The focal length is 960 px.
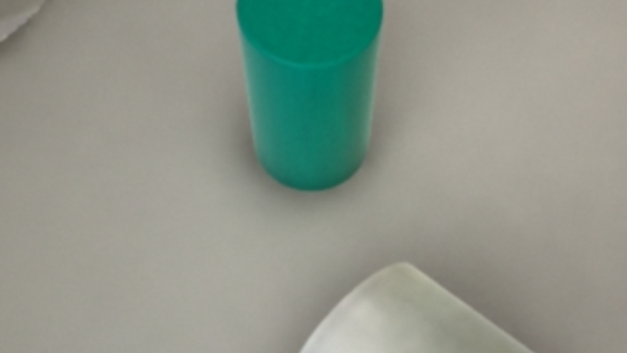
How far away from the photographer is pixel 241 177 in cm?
23.8

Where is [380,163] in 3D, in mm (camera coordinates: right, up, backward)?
(17, 3, -239)

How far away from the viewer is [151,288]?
22.6cm

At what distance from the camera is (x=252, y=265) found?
0.23m

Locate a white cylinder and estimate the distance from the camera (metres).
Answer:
[395,338], 0.180 metres

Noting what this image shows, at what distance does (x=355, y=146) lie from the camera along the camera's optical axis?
0.22m

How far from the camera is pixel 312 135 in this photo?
20.7cm

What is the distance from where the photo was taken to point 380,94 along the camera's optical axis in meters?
0.25

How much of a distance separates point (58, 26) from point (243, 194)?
6.7 centimetres

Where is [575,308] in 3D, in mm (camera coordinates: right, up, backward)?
(62, -32, -223)

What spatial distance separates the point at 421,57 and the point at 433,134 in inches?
0.89

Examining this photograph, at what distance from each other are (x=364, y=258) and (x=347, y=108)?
45mm

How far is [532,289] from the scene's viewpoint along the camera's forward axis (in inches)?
8.86

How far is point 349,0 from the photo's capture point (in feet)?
0.61

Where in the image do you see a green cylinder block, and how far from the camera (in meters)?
[317, 130], 0.205 meters
